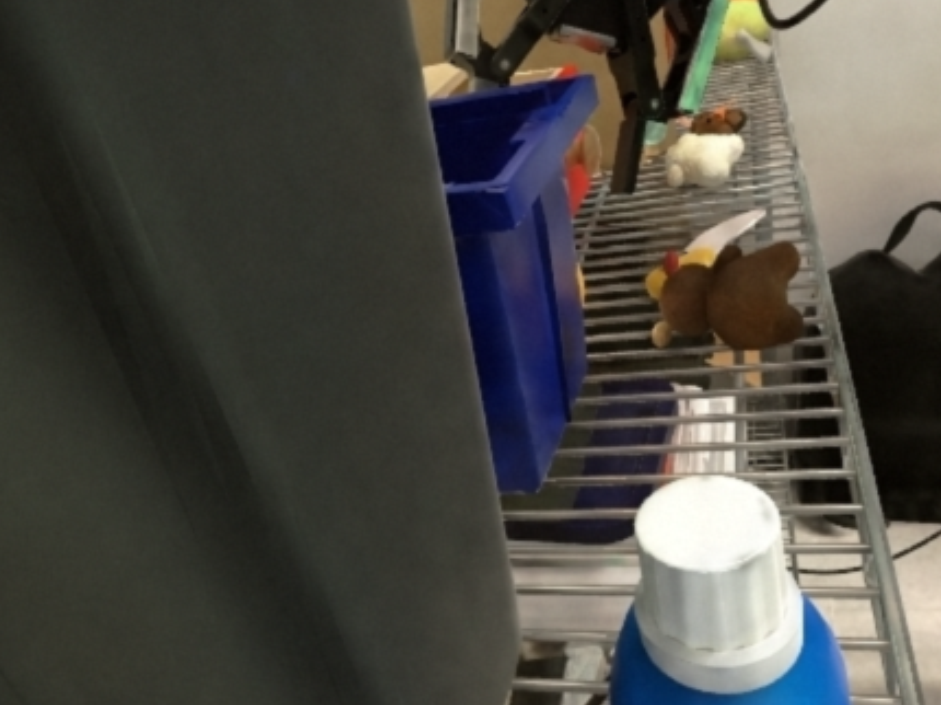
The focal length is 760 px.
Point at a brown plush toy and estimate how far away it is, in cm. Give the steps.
Location: (756, 294)
Edge pixels: (658, 299), (787, 294)
Size in pixels = √((787 - 658)² + (299 - 294)²) = 129 px
Actual size ≈ 6.1 cm
Distance from the camera = focal length × actual size / size in pixels = 760 × 6.1 / 129 = 35.9 cm
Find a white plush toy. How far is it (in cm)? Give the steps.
Location: (716, 158)
Edge pixels: (665, 160), (737, 160)
Size in pixels = 737 - 665 = 72 px
Actual size ≈ 5.3 cm
Distance from the camera = focal length × actual size / size in pixels = 760 × 5.3 / 72 = 55.9 cm
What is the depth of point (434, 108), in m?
0.329
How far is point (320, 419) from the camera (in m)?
0.124
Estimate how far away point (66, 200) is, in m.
0.078
